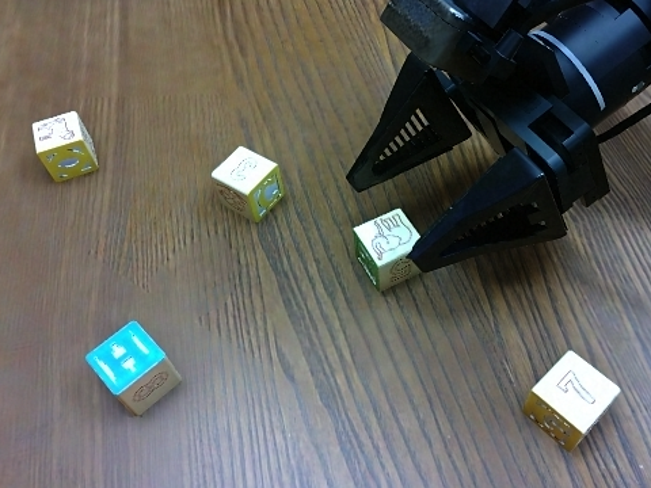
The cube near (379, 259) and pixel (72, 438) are 7.3 in apart.
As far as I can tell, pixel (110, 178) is 17.3 in from the camera.
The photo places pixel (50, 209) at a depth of 16.8 in.
